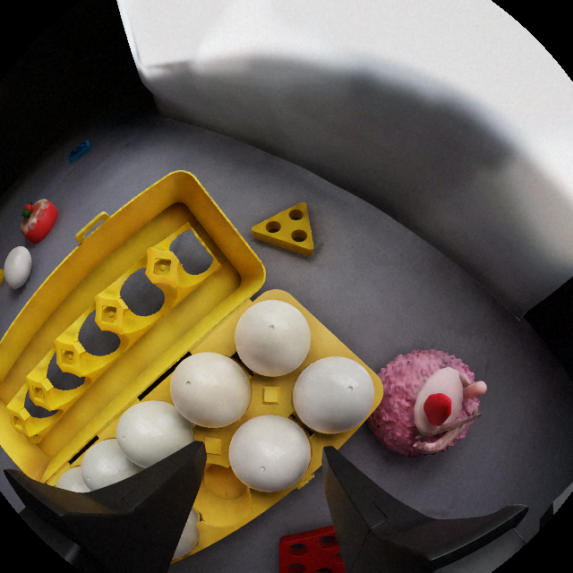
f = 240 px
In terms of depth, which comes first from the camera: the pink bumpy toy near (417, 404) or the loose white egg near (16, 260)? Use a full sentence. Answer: Depth-wise, of the pink bumpy toy near (417, 404) and the loose white egg near (16, 260), the nearer is the pink bumpy toy.
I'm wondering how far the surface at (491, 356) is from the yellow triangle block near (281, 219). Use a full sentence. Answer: The distance separating the yellow triangle block near (281, 219) and the surface at (491, 356) is roughly 8.4 inches.
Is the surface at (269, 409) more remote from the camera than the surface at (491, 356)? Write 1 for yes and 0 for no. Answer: 0
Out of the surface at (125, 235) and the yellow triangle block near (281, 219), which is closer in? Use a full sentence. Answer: Comparing the surface at (125, 235) with the yellow triangle block near (281, 219), the nearer to the camera is the surface at (125, 235).
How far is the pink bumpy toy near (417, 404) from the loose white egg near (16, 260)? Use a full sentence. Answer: Measured in 3D, the distance from the pink bumpy toy near (417, 404) to the loose white egg near (16, 260) is 15.6 inches.
